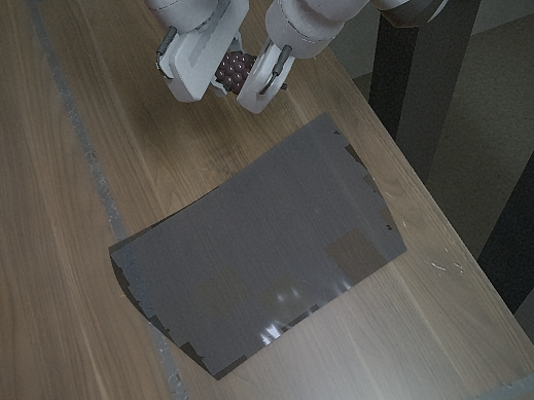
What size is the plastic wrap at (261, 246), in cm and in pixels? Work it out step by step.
Actual size ≈ 41.3 cm
Opposite edges: (151, 322), (369, 173)
Size in pixels = √((369 - 151)² + (322 - 173)²) = 264 px
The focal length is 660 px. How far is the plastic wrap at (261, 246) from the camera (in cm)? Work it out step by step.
Distance from the camera = focal length · actual size / size in pixels = 660 · 41.3 / 264 = 103.2 cm
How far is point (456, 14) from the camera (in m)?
1.33
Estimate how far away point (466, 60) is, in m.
2.28
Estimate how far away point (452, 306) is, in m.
0.92
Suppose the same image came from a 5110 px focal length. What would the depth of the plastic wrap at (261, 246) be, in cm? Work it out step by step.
Distance from the camera = focal length · actual size / size in pixels = 5110 · 41.3 / 264 = 799.4 cm
